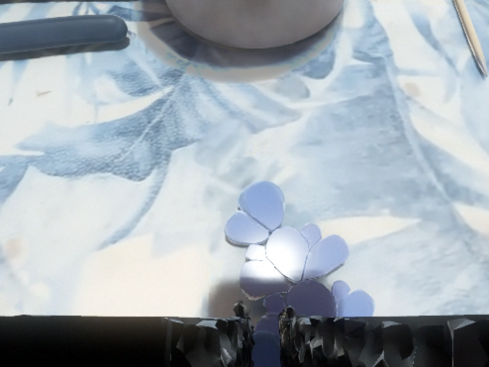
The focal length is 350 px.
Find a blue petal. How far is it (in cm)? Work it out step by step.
Pixel: (244, 235)
Opposite edges: (236, 243), (255, 219)
Apparent span = sqrt((255 - 236)^2 + (243 - 219)^2) = 31 px
True span ≈ 1.2 cm
Distance from the camera = focal length * true span / apparent span = 350 * 1.2 / 31 = 13.5 cm
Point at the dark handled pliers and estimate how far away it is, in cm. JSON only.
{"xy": [43, 39], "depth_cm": 17.0}
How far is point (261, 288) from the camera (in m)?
0.125
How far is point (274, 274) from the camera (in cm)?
12.7
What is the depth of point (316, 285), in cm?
12.5
